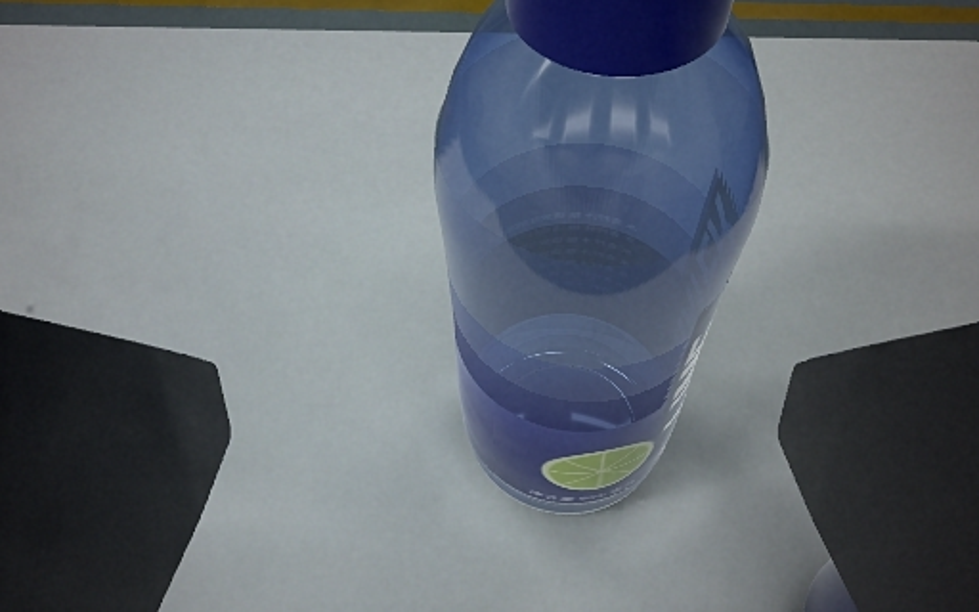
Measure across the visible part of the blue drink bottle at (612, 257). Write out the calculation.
Physical span: about 6.5 cm
Opposite edges: (445, 257), (739, 257)
Span in pixels = 739 - 445 = 294 px
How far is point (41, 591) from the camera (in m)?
0.06
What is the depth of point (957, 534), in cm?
6.6
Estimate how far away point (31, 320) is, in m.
0.06
